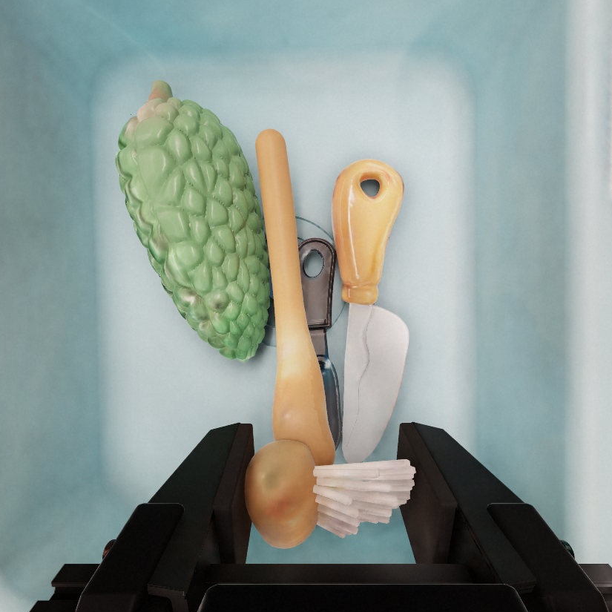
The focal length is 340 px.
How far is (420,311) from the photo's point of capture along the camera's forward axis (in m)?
0.148

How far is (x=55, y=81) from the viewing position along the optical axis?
13.1 cm

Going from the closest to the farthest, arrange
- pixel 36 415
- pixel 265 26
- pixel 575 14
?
pixel 575 14 < pixel 36 415 < pixel 265 26

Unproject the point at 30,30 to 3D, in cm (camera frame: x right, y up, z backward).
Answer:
(-9.1, 9.0, -12.1)

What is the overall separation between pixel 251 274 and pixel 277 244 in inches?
0.68

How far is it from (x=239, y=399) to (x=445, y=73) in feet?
0.543

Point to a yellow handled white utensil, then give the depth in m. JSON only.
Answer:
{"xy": [363, 429], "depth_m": 0.144}

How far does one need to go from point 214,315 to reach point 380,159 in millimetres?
99

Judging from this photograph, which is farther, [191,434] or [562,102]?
[191,434]

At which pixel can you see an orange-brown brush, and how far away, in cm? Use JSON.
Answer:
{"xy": [304, 463], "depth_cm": 7.3}

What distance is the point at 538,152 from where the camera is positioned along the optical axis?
0.340 ft

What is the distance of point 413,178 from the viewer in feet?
0.493

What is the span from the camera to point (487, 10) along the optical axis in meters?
0.121

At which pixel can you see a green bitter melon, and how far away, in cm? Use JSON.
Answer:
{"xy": [202, 242], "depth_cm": 11.1}

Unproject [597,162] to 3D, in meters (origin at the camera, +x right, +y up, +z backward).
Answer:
(0.076, 0.037, -0.088)

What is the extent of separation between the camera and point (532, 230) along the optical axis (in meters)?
0.105

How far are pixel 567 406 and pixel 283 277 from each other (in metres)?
0.090

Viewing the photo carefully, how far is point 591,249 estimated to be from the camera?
88mm

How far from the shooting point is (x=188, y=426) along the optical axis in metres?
0.150
